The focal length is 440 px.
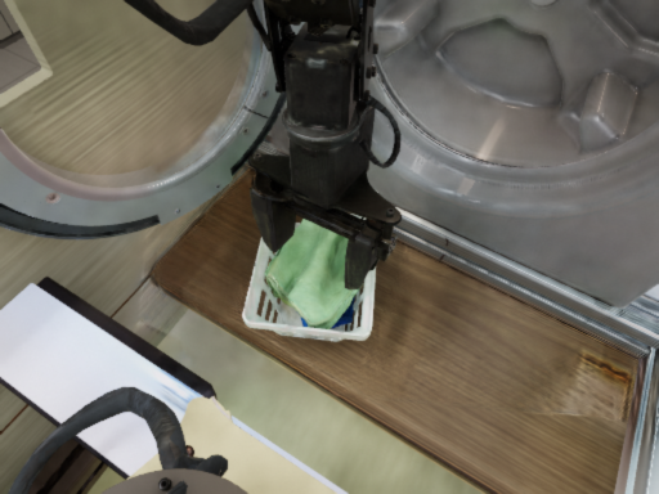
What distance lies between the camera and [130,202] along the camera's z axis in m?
0.30

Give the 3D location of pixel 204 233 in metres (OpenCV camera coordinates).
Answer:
(-0.130, -0.014, 0.452)

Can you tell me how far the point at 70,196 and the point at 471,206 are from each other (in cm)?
30.6

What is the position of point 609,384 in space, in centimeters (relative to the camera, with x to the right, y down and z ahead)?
(24.6, 12.1, 38.5)

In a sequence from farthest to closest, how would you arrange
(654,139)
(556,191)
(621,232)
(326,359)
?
(326,359)
(556,191)
(621,232)
(654,139)

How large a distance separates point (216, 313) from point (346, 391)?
13.8 cm

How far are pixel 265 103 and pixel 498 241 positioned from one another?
23.6cm

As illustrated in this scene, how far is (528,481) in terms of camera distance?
0.34m

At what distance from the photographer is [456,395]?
373 millimetres

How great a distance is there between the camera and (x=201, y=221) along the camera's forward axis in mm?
460

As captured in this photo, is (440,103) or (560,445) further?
(440,103)

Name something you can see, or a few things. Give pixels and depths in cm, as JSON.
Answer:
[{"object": "white plastic basket", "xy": [287, 313], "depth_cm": 40.6}]

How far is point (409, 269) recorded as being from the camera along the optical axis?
440mm

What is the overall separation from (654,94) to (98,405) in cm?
42.0

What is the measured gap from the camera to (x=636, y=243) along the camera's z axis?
0.33 m

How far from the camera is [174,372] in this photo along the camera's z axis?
0.925 ft

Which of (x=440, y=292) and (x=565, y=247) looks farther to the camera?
(x=440, y=292)

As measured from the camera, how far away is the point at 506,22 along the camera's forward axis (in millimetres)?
374
